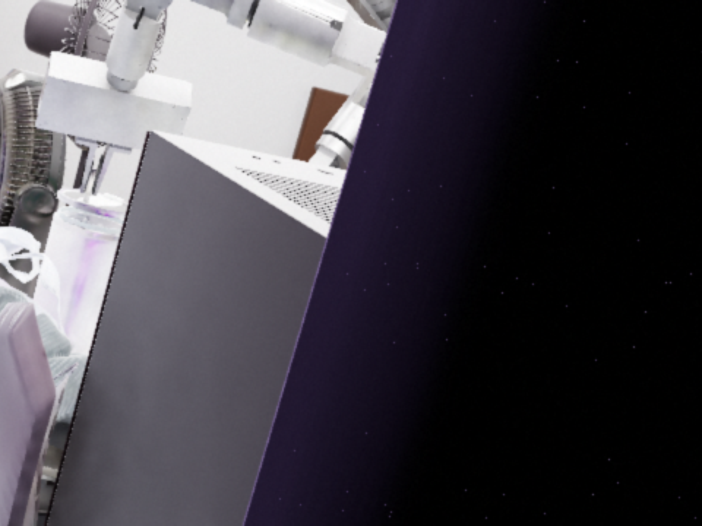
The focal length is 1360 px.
Question: Say the depth of the pale upright slab near (6,373). Measure in cm.
Answer: About 105.3 centimeters.

Question: How far back from the lens is the white plastic bag near (9,244) in cm?
Answer: About 161.5 centimeters.

Question: Tell me: point (556,31) or point (632,420), which is nearer the camera?
Answer: Point (556,31).

Question: What depth does the camera see point (312,494) at in cm?
Answer: About 68.8 centimeters.

Question: Please compute the straight-line distance between point (312,494) and the white plastic bag near (9,244). Measure in cm.
Answer: About 101.4 centimeters.

